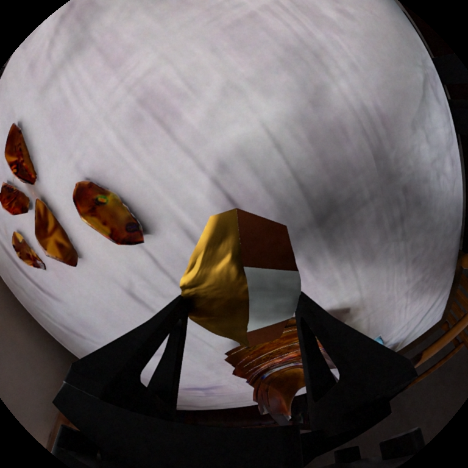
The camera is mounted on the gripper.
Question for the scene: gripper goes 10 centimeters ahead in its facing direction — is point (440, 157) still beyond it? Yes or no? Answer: No
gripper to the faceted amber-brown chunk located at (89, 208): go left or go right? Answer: Left
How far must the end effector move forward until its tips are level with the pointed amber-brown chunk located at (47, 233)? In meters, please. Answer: Roughly 0.052 meters
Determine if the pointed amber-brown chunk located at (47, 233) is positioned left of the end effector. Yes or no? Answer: Yes
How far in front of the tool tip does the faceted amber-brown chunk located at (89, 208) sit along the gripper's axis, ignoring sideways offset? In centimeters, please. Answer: Roughly 4.6 centimeters
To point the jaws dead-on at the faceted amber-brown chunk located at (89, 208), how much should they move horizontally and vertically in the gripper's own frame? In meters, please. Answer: 0.128 meters left, then 0.043 meters up
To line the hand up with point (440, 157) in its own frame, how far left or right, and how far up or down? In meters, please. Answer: 0.224 meters right, then 0.107 meters up
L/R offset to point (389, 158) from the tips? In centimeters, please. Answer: 13.4 centimeters right
